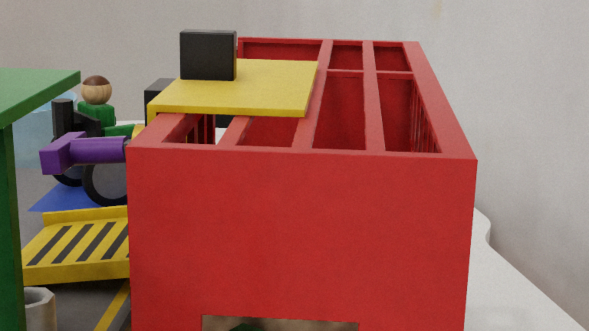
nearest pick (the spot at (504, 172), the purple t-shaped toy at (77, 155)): The purple t-shaped toy at (77, 155).
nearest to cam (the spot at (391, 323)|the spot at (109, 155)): The spot at (391, 323).
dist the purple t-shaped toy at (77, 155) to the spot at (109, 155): 0.016 m.
